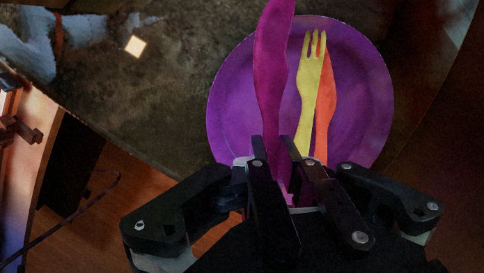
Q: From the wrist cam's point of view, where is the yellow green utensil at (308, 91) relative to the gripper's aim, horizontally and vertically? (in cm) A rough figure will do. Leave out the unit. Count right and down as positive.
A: [5, -2]
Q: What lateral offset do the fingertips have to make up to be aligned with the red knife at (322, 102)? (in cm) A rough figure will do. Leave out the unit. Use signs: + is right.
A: 6
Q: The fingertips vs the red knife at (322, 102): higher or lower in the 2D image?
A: lower
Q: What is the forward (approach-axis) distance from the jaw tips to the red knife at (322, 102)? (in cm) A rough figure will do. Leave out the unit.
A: 7
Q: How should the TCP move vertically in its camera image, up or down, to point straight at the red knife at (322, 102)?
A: up
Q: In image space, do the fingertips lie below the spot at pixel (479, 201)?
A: no
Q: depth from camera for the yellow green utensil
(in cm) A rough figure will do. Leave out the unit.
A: 23
